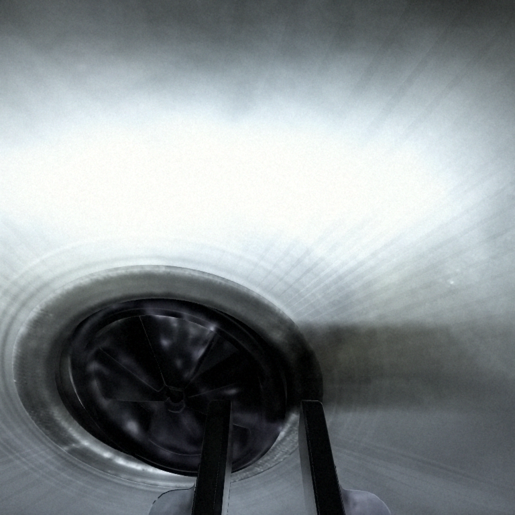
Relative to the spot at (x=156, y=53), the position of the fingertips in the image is lower.
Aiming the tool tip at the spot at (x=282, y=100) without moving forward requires 3 mm to the right and 99 mm up.
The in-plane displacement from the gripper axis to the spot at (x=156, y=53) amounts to 25 mm to the left and 109 mm up.
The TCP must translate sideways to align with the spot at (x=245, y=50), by 5 mm to the left.
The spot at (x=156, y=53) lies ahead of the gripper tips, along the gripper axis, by 6 mm.
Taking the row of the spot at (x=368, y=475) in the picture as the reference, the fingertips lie above it.
